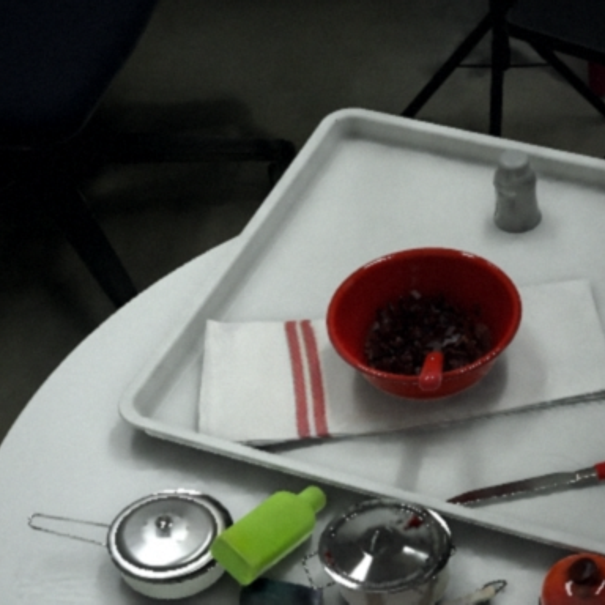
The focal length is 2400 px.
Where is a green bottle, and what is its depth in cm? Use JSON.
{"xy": [262, 536], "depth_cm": 187.0}
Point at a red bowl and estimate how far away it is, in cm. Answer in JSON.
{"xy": [490, 281], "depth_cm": 203.7}
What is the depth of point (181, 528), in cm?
189.3
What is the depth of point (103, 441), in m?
2.026
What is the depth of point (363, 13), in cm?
370.5
